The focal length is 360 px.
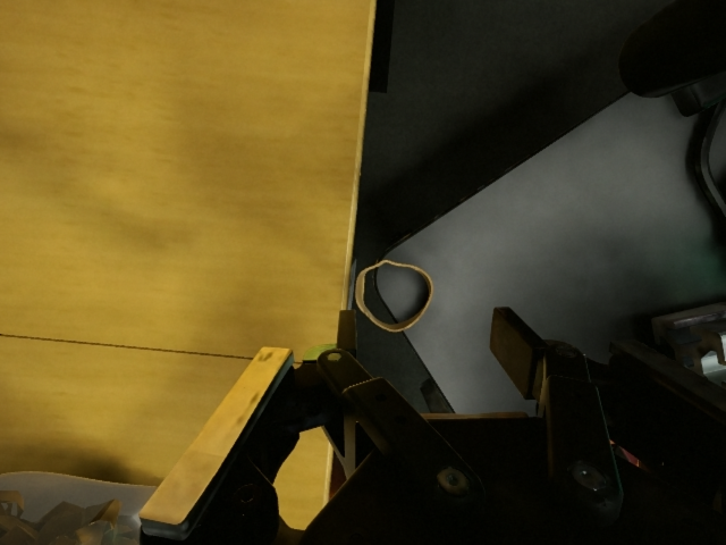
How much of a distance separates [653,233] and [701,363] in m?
0.077

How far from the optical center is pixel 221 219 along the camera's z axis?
212 mm

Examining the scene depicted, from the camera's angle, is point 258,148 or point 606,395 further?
point 258,148

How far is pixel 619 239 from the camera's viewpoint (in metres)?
0.213

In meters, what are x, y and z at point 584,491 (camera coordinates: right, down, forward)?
(0.040, 0.039, 0.065)

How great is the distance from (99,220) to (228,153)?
85mm

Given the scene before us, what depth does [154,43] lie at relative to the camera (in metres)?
0.205

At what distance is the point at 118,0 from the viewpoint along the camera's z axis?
20.4 cm

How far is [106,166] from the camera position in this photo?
209 millimetres

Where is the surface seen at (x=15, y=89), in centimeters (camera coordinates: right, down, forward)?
(-19.8, -10.5, 20.6)

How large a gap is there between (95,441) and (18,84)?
212mm

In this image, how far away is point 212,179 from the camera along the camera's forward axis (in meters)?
0.210

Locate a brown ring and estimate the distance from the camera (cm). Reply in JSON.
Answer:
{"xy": [396, 327], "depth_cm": 20.7}

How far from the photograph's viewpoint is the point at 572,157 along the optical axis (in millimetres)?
209

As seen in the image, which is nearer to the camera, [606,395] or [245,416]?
[245,416]

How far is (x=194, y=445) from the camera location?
0.255ft

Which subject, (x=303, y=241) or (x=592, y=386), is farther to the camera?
(x=303, y=241)

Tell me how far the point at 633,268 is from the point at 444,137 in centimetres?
80.7
